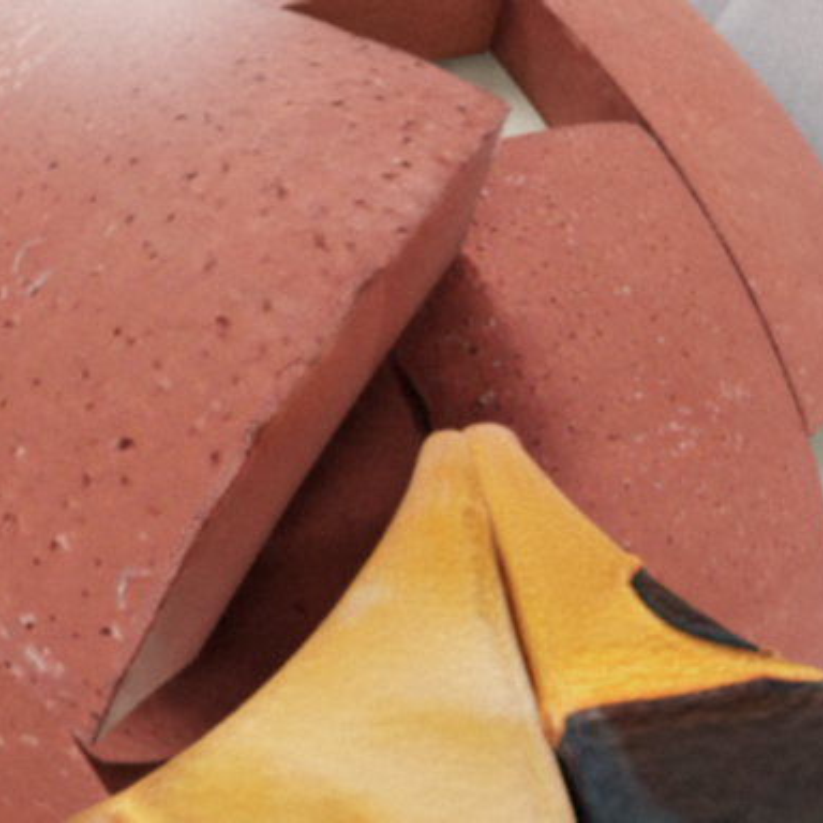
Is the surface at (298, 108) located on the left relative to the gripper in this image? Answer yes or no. Yes.
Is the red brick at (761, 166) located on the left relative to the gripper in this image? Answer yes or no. No.
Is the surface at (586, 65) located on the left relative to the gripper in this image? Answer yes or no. No.
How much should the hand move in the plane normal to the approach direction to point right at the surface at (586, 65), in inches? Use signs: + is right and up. [2, 4]
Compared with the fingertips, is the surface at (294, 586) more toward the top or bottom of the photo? Bottom.
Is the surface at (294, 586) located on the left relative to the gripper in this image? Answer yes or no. Yes.
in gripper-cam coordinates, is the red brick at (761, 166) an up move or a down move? up
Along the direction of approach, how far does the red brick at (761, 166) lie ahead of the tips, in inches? 4
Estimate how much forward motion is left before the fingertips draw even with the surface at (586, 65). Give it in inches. 5
